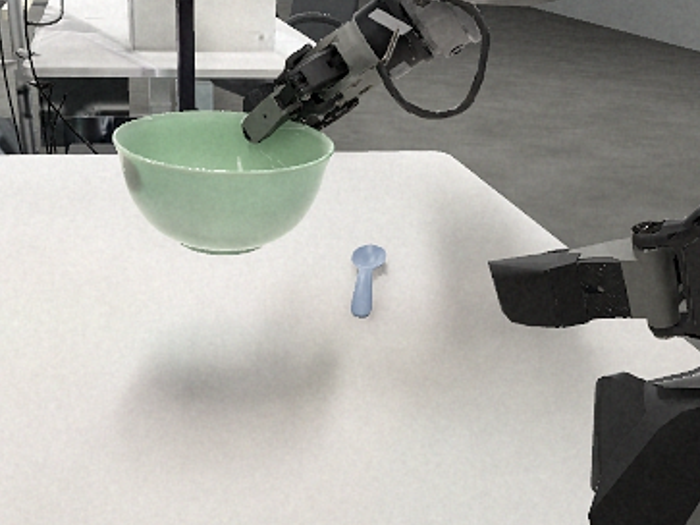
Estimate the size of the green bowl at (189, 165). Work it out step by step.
Actual size: about 12.9 cm
Edge pixels: (125, 182), (321, 182)
Apparent size = 321 - 125 = 196 px
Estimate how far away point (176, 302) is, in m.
0.811
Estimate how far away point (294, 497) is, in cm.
55.5
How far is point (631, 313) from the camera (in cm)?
26.8
